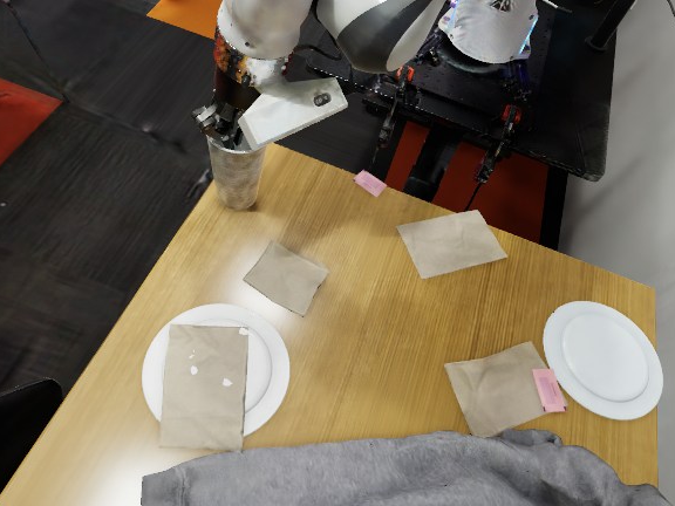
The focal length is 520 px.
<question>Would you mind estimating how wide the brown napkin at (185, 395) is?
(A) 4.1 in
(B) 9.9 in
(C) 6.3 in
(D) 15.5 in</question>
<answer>A</answer>
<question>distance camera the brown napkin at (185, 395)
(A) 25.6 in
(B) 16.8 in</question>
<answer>A</answer>
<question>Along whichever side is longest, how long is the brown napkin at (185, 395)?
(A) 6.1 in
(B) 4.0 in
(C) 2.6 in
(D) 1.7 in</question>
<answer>A</answer>
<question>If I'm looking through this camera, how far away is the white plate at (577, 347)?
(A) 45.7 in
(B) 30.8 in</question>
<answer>B</answer>
